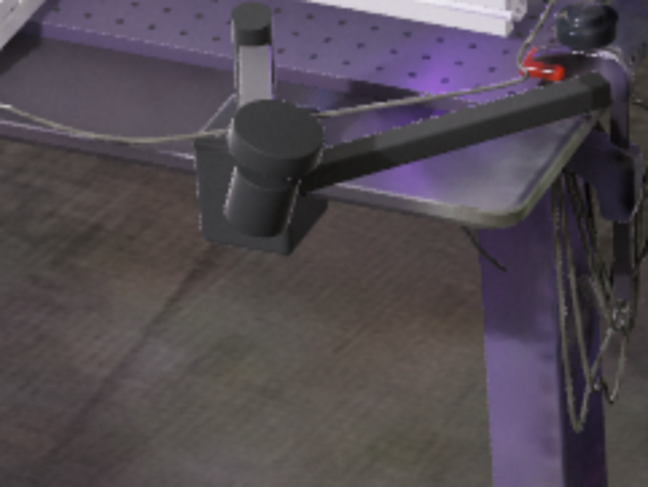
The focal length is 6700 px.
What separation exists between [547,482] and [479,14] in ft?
1.39

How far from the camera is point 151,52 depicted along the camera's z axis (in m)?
4.74

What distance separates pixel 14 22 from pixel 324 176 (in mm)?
562

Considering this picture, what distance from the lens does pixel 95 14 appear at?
188.02 inches

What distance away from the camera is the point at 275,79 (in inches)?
180.13

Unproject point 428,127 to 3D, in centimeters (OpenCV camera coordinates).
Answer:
(6.7, -7.4, 427.7)

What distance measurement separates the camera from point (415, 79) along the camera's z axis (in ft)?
15.35

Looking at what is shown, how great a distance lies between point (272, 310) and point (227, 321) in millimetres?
42

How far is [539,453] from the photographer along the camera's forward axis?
4955 millimetres

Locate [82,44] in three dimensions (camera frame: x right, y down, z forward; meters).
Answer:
(-0.172, -0.141, 4.767)

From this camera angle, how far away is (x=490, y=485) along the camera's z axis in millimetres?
5609

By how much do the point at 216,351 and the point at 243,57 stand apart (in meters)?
1.32

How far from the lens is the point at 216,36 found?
4.74 metres

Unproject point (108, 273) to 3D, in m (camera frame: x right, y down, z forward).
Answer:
(-0.190, 0.026, 5.936)

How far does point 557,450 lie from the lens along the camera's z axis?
4946mm

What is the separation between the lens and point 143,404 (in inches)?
226.35
